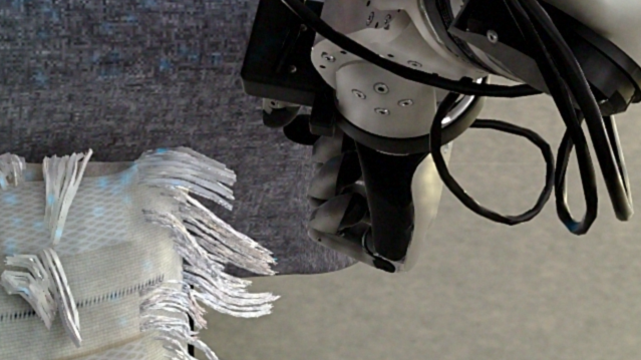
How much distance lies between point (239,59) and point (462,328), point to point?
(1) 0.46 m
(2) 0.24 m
(1)
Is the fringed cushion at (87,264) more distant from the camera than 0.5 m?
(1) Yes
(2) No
(1)
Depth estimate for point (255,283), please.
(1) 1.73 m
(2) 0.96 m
(1)
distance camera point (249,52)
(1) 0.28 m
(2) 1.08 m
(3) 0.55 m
(2)
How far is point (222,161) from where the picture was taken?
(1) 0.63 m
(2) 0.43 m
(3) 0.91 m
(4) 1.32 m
(4)
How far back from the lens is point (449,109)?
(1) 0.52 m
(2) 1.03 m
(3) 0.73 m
(2)
